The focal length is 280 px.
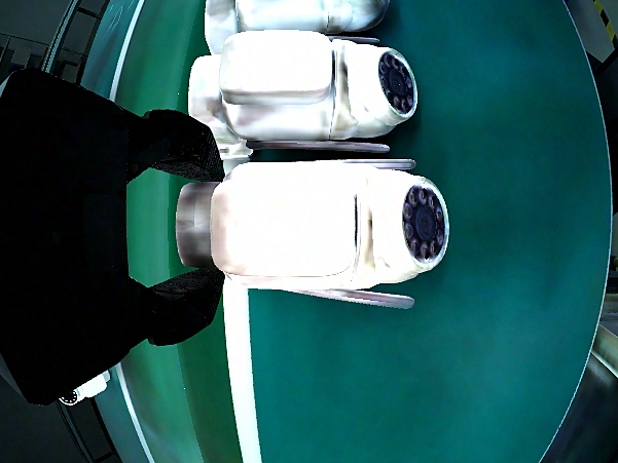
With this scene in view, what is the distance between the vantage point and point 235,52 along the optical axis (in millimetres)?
151

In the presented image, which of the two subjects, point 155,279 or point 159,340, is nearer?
point 159,340

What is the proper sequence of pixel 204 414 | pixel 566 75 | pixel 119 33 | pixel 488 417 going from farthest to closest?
pixel 119 33 → pixel 204 414 → pixel 488 417 → pixel 566 75

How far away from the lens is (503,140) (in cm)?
18.4

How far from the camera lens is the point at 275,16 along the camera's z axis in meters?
0.185

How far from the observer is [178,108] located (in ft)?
1.168

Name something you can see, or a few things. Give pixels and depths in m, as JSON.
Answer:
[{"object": "white rail", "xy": [231, 296], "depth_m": 0.314}]

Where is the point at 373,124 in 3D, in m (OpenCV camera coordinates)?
(0.046, -0.077, 0.184)

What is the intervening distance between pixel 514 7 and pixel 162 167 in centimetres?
34.9

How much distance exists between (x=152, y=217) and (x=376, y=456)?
457 mm

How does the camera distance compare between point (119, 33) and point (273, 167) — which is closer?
point (273, 167)

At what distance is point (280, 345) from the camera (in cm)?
28.7

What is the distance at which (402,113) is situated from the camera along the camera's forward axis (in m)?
0.182

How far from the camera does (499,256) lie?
0.191 m

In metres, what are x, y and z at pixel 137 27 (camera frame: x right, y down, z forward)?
(-0.424, -0.504, 0.452)

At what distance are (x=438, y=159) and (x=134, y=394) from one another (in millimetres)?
756

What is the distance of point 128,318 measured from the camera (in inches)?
2.79

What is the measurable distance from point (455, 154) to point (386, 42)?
0.133 meters
